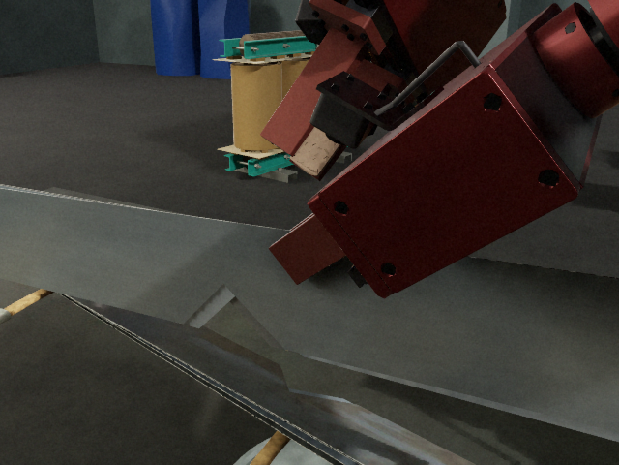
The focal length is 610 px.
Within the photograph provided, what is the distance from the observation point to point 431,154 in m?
0.18

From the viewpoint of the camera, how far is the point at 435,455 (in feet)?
1.26

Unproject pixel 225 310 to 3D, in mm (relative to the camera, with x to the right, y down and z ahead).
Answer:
(-243, 226, 1767)

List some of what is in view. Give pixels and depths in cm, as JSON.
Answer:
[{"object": "flat sheet", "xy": [577, 425], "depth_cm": 27.9}]

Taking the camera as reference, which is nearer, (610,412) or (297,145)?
(610,412)

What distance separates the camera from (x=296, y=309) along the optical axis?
32.4 cm

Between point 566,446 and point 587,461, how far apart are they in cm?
5.0

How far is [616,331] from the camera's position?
251mm

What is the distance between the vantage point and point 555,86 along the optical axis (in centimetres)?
20.3

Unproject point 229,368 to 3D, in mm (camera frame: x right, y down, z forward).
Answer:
(-58, 98, 439)

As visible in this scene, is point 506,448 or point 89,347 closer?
point 506,448

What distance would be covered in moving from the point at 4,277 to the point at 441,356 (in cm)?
32.3

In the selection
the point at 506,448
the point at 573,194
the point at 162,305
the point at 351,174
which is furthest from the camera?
the point at 506,448

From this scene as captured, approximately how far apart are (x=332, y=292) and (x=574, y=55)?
157 millimetres

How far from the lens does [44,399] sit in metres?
1.37

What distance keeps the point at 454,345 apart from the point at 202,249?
142mm

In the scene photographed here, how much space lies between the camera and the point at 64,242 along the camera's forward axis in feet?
1.28

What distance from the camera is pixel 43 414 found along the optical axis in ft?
4.34
